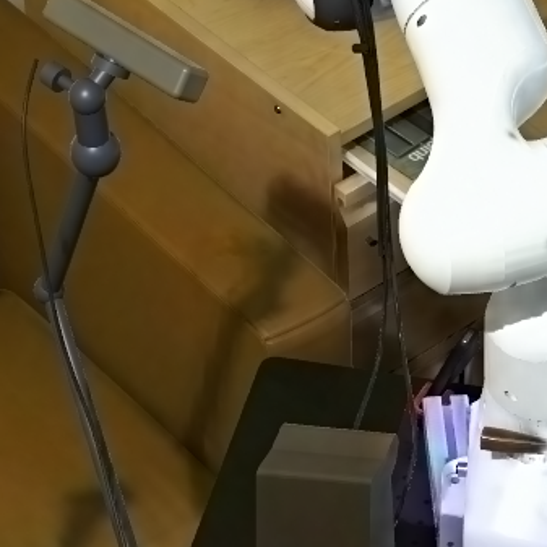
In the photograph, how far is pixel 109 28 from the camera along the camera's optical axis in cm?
290.1

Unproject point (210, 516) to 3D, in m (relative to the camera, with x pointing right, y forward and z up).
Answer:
(-0.057, 3.181, -0.219)

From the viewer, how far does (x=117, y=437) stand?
3673 millimetres

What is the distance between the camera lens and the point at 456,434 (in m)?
3.16

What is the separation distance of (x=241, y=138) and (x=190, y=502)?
400 millimetres

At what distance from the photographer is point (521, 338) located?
9.567 feet

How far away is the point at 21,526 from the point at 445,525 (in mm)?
651

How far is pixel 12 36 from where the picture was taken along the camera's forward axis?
12.436 ft

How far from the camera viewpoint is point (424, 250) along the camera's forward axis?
281.7 centimetres

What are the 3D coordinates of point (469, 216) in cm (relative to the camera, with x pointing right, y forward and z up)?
(15.6, 280.3, 4.5)

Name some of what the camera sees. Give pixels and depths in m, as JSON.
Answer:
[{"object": "grey-brown case", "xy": [335, 497], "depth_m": 2.845}]

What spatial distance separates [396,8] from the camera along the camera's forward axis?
116.18 inches

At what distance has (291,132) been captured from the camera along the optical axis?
3635 millimetres
